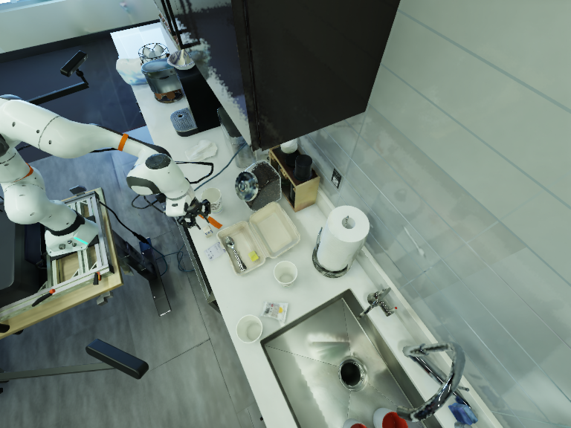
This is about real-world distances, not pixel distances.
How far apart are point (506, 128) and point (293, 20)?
0.396 m

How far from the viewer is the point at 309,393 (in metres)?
1.001

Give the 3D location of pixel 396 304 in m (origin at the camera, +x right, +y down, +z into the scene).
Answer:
(0.414, 0.336, 0.957)

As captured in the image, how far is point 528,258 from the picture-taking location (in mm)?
480

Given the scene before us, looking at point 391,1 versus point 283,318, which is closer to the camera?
point 391,1

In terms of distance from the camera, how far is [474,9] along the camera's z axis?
15.65 inches

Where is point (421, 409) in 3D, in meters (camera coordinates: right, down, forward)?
(0.306, 0.441, 0.580)

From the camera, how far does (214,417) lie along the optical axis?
59.70 inches

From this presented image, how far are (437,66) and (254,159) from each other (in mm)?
984

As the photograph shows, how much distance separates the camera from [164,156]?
783 millimetres

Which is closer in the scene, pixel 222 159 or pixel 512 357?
pixel 512 357

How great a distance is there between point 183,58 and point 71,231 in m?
0.964

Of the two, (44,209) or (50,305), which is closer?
(44,209)

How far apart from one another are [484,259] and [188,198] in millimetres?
839

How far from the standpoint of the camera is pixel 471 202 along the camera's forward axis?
1.761 ft

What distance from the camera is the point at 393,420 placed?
3.132 ft

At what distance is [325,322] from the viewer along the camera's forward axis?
3.715 ft
